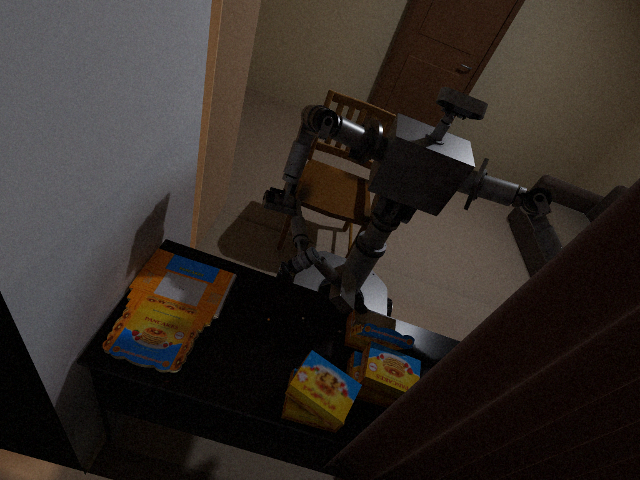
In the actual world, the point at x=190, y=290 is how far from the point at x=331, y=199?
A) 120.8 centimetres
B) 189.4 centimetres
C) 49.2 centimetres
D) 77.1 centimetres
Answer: A
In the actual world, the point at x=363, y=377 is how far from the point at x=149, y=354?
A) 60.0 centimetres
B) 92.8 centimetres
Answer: A
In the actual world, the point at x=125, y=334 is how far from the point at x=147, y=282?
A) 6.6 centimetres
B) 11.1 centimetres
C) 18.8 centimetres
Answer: C
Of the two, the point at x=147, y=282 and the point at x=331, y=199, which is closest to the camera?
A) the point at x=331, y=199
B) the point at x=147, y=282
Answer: B
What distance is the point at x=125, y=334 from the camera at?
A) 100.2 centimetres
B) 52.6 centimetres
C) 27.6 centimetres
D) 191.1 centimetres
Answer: A
